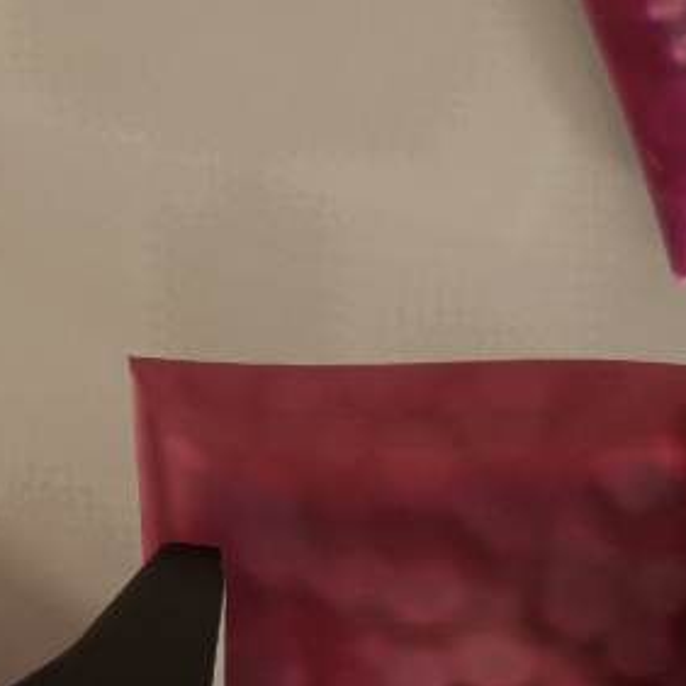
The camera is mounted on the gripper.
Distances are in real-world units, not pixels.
Kindly provide the distance between point (431, 550) and point (407, 363). Reply in plain English.
Answer: Measured in 3D, the distance from point (431, 550) to point (407, 363) is 1.2 cm.
Say whether point (164, 550) is located less than 5.5 cm from the camera that shot this. Answer yes or no.
Answer: no
Roughly how far is the red packet @ (478, 619) from point (186, 640) in the actual scene? Reply in plain English.
Answer: Point (186, 640) lies at a distance from the red packet @ (478, 619) of about 3.1 cm.
